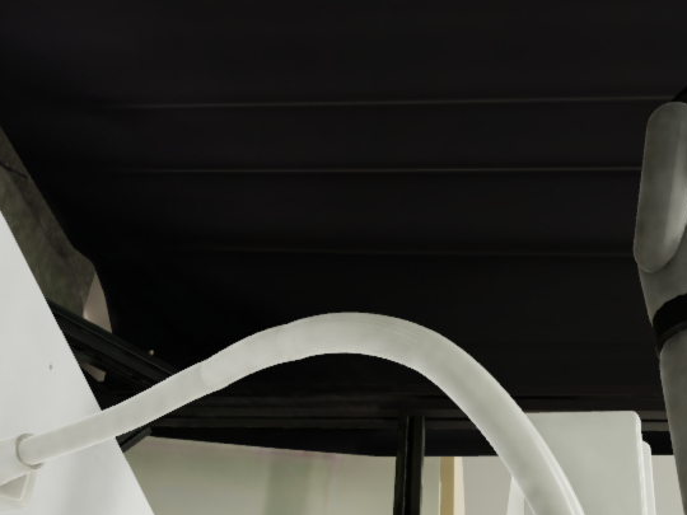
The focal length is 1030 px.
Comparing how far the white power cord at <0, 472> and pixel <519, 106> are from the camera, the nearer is the white power cord at <0, 472>.
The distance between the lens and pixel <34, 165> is 1.8 m.
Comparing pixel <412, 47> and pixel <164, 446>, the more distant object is pixel <164, 446>.
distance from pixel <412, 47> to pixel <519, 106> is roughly 0.2 m
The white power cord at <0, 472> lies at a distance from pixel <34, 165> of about 1.5 m.
